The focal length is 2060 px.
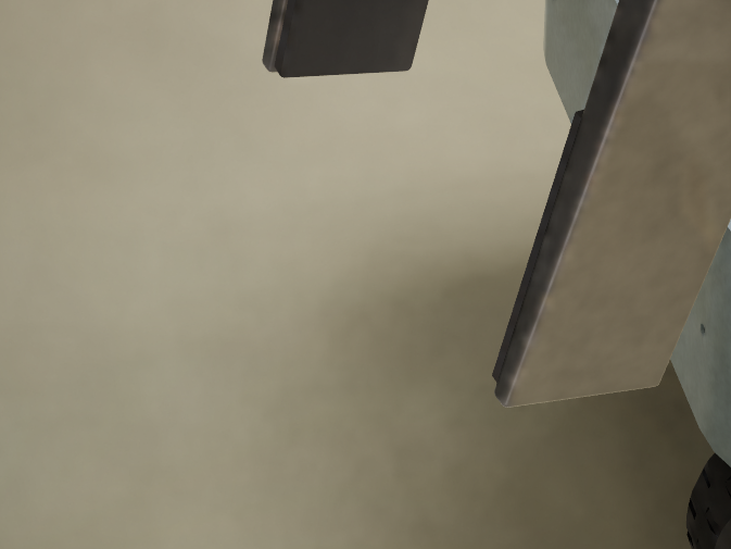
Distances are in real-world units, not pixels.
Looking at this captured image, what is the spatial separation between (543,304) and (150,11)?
151.9 centimetres

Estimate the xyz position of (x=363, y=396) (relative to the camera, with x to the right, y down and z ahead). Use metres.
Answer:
(-0.001, 0.083, 1.414)

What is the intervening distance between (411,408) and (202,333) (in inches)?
6.60

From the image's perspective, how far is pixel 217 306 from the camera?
1.49 metres

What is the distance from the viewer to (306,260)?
1528 millimetres

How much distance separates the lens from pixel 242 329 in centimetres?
147.0

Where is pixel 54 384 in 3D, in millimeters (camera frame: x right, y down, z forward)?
(-215, 76, 1430)

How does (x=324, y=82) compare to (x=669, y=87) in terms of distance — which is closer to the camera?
(x=669, y=87)

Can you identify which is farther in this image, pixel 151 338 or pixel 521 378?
pixel 151 338

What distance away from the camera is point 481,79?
1704 mm

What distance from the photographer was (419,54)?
173.5cm

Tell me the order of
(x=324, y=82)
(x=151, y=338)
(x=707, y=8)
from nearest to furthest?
(x=707, y=8) < (x=151, y=338) < (x=324, y=82)

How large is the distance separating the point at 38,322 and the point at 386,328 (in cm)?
25.0

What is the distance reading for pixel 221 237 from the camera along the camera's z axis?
1551mm

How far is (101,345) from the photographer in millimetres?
1460

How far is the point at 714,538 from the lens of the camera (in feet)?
3.80

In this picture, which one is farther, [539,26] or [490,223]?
[539,26]

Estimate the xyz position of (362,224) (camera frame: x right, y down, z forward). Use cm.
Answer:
(-0.2, -3.8, 156.0)

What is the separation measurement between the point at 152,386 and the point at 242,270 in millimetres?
137

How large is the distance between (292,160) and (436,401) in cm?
29.8

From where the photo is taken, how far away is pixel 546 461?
1.36 metres

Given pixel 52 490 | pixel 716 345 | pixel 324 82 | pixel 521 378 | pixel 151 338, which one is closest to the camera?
pixel 521 378

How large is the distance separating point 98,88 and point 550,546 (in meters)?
0.62
